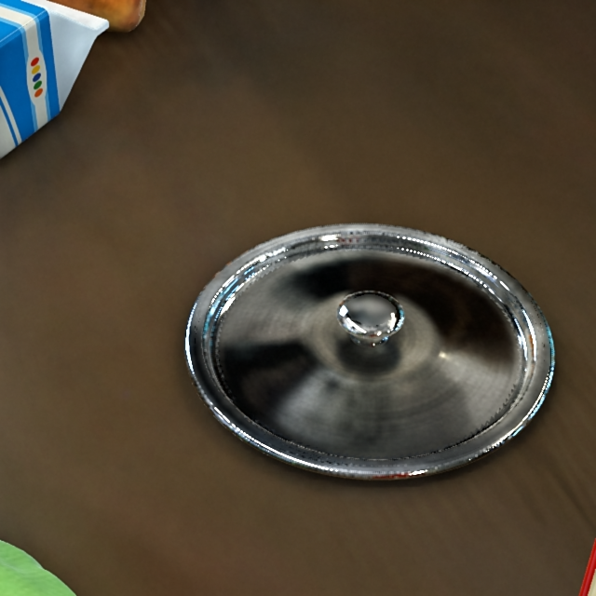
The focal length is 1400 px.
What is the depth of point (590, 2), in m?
0.516
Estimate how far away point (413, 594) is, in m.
0.315
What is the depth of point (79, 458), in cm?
34.4
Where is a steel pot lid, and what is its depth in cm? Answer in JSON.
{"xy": [264, 335], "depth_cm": 37.3}
